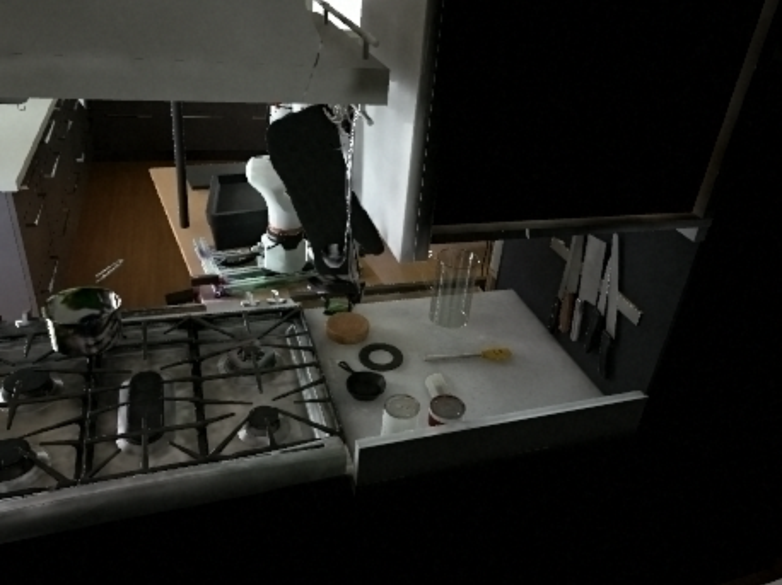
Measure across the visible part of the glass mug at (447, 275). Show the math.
True span ≈ 22.3 cm
Opposite edges: (438, 325), (453, 247)
Span in pixels = √((453 - 438)² + (325 - 247)²) = 79 px
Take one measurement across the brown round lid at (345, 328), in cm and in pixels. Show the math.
True span ≈ 10.9 cm
Opposite edges: (326, 328), (368, 328)
Span in pixels = 368 - 326 = 42 px
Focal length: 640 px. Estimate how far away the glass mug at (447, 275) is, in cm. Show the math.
Depth = focal length · true span / span in pixels = 640 · 22.3 / 79 = 180.7 cm
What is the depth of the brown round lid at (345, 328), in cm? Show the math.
Depth = focal length · true span / span in pixels = 640 · 10.9 / 42 = 166.1 cm
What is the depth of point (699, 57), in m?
1.078
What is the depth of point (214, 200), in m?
2.265
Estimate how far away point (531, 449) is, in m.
1.409
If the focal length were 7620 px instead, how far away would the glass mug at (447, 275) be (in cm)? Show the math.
Depth = focal length · true span / span in pixels = 7620 · 22.3 / 79 = 2151.0 cm
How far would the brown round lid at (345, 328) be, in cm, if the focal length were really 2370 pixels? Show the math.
Depth = focal length · true span / span in pixels = 2370 · 10.9 / 42 = 615.1 cm
